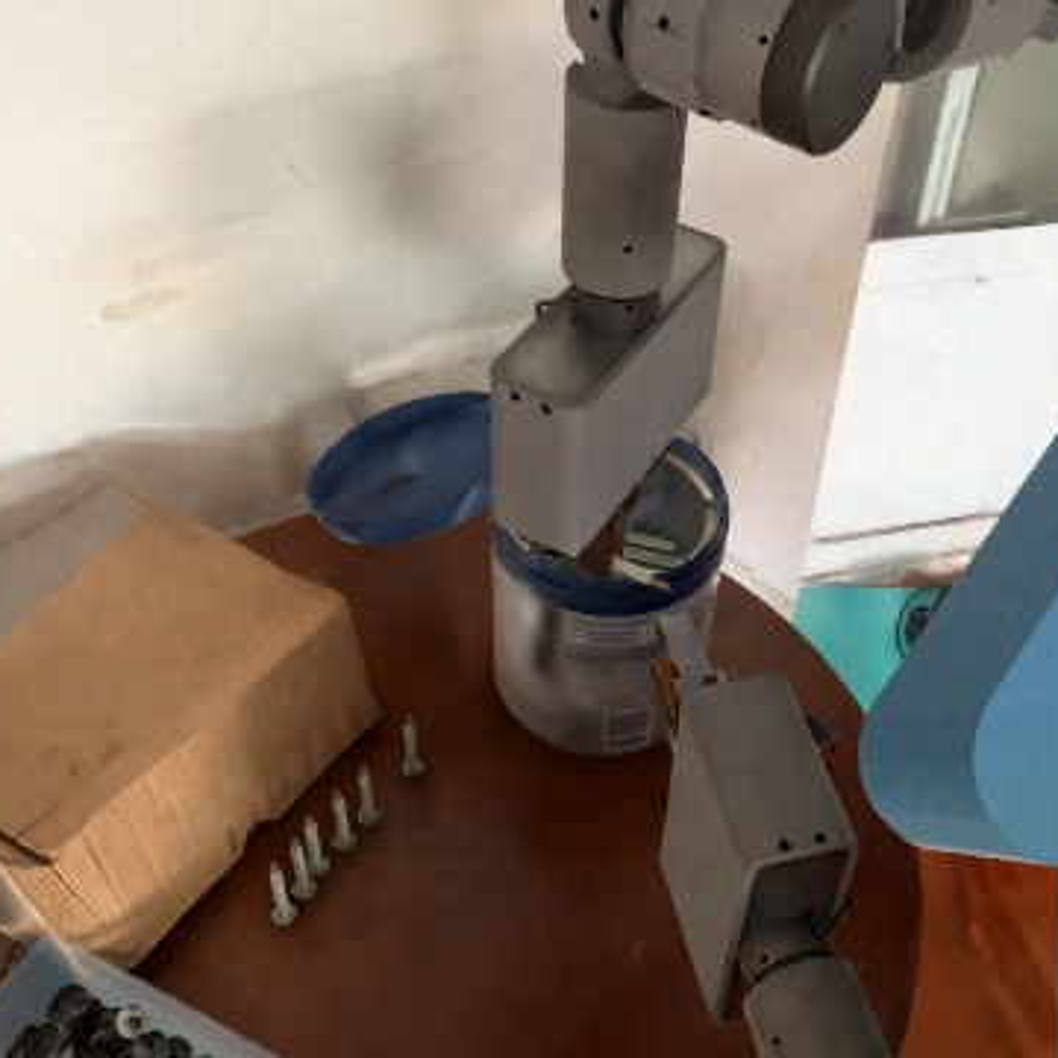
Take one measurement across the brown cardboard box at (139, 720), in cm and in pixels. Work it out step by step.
Real size ≈ 17.2 cm
Opposite edges: (38, 602), (243, 840)
Size in pixels = √((243 - 38)² + (840 - 602)²) = 314 px
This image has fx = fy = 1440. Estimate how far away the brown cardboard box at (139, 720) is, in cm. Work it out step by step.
Distance from the camera = focal length × real size / size in pixels = 1440 × 17.2 / 314 = 78.9 cm
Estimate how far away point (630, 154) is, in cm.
53.1
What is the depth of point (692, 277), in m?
0.626
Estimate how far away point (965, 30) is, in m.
0.591
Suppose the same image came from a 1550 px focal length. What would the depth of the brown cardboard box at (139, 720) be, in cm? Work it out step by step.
Distance from the camera = focal length × real size / size in pixels = 1550 × 17.2 / 314 = 84.9 cm
